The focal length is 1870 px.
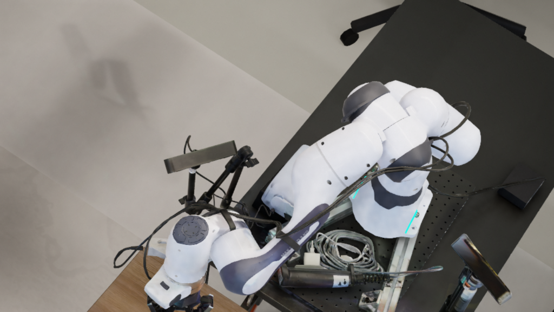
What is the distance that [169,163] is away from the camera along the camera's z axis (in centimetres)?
399.4

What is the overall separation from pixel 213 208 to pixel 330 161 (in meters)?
0.26

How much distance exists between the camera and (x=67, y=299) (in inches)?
194.94

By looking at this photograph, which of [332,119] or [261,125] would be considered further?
[261,125]

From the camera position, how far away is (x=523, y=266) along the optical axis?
5.47 m

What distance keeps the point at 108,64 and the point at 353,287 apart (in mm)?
1511

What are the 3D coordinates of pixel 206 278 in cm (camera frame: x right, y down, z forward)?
(-18.0, 31.4, 479.2)

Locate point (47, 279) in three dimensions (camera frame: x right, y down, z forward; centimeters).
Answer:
(-61.0, 32.9, 497.3)

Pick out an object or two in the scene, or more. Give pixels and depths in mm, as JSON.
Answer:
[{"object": "white charger", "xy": [316, 257], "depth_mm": 4284}, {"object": "enabling switch", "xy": [311, 274], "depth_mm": 4230}]

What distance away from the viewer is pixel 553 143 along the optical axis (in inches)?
189.09

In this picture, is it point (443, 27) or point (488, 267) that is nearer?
point (488, 267)

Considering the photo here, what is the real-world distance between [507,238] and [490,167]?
224 millimetres

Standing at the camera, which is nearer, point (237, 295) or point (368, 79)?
point (368, 79)

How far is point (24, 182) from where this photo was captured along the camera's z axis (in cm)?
515.9

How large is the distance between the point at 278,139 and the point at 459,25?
77.7 centimetres

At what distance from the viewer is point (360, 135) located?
3.72 metres

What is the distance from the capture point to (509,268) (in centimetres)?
545.4

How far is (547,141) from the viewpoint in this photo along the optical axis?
15.760ft
